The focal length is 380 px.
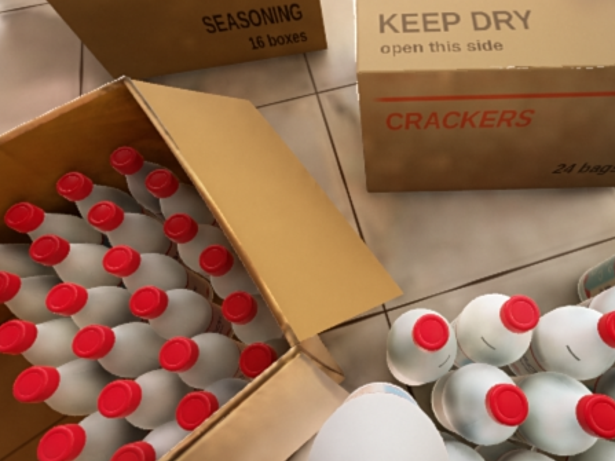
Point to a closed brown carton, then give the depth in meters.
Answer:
(443, 106), 0.395 meters

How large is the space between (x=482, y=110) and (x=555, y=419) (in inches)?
12.11

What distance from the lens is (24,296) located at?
455 mm

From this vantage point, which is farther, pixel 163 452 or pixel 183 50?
pixel 183 50

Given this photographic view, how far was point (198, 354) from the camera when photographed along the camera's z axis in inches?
14.91

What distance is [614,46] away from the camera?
1.063ft

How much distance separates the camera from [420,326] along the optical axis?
11.58 inches

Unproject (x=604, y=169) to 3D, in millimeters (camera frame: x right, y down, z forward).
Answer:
(424, -86, 469)

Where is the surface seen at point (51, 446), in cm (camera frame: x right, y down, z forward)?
(-19.5, 17.1, 36.5)

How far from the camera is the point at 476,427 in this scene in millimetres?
303

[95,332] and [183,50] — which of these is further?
[183,50]

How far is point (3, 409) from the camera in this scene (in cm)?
56.2

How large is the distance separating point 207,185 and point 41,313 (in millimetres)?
247

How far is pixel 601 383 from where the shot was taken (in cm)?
33.5

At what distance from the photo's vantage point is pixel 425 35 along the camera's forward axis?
0.373 m

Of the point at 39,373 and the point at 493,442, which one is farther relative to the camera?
the point at 39,373

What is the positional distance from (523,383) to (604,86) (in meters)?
0.312

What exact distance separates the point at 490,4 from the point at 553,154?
208 mm
